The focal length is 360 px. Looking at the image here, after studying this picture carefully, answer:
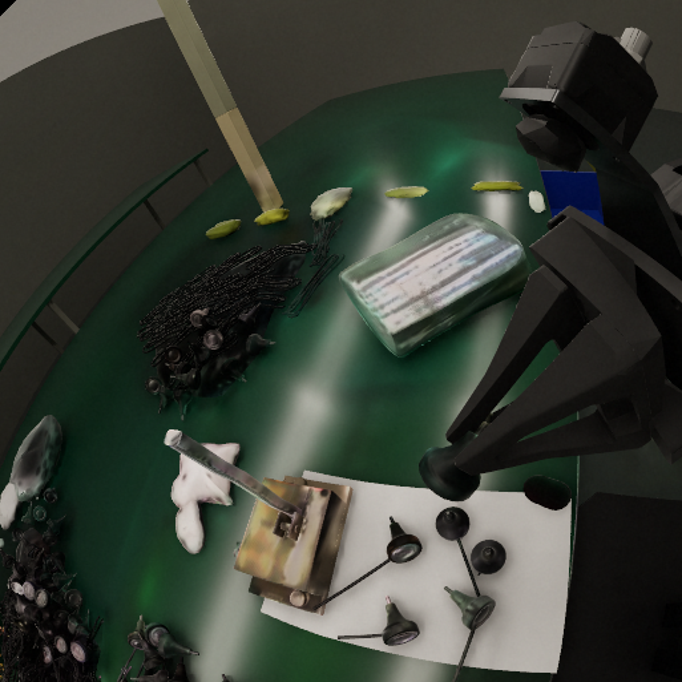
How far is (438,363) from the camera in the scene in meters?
0.35

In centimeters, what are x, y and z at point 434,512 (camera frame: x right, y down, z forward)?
(7.1, 13.3, 24.8)

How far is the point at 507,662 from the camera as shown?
5.95 inches

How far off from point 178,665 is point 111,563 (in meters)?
0.18

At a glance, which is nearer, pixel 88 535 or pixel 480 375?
pixel 480 375

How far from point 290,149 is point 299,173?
410 mm

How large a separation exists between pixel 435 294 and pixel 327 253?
271 mm

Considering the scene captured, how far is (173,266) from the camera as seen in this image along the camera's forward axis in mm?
841

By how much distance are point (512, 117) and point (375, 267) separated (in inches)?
32.43

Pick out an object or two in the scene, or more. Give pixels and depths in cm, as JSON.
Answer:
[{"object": "dark bell-shaped cone", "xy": [396, 633], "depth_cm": 17.6}]

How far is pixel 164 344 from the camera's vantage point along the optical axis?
0.55 meters

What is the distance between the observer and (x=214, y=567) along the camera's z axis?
0.28 m

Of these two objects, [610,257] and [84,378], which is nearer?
[610,257]

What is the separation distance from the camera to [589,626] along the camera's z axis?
1.294 feet

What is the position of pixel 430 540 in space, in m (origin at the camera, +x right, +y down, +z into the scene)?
(0.065, 0.151, 0.235)

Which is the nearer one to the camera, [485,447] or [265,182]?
[485,447]

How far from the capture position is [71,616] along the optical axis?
0.27 meters

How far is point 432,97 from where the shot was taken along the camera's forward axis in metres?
1.25
